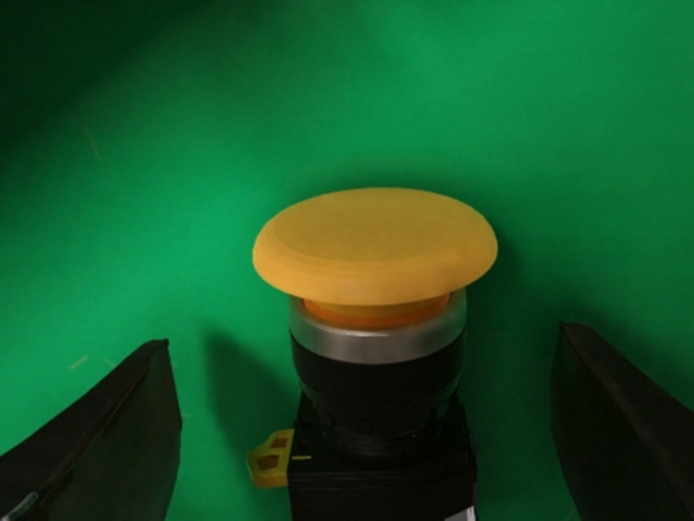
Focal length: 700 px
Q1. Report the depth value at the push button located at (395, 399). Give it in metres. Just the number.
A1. 0.105

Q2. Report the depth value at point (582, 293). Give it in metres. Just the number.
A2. 0.131

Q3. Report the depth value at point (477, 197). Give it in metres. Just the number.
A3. 0.126

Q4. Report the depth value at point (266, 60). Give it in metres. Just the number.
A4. 0.119

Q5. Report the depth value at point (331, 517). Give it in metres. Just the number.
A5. 0.116

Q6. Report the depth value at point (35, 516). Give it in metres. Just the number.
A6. 0.070

